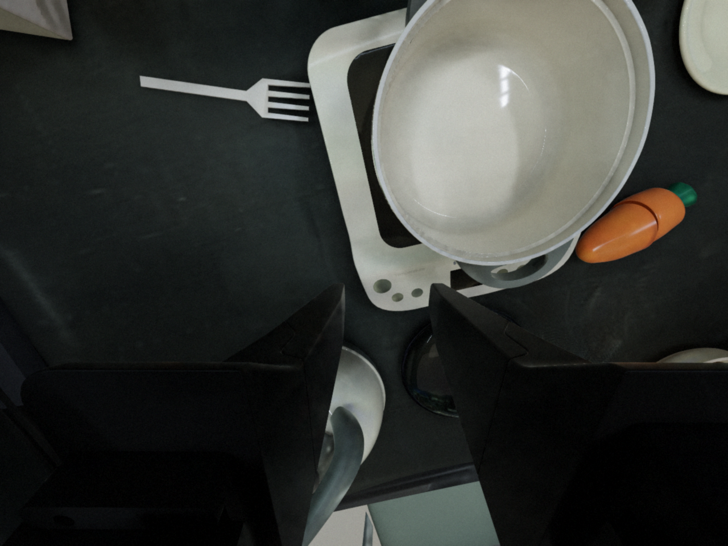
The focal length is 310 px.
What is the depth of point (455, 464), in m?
0.322
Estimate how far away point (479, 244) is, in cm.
16.8
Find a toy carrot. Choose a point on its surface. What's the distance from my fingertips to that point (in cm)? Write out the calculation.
Where the fingertips would meet: at (387, 297), depth ≈ 11.3 cm
Toy carrot: at (671, 202), depth ≈ 20.4 cm
Ahead = object depth − fingertip depth = 20.4 − 11.3 = 9.1 cm
Right of the fingertips ≈ 19.6 cm
Down from the fingertips ≈ -5.6 cm
Distance = √(ahead² + right² + down²) = √(9.1² + 19.6² + (-5.6)²) = 22.3 cm
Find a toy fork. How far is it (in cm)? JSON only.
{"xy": [260, 100], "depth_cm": 20.0}
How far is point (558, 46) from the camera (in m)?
0.149
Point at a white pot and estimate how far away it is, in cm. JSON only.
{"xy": [471, 104], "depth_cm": 17.4}
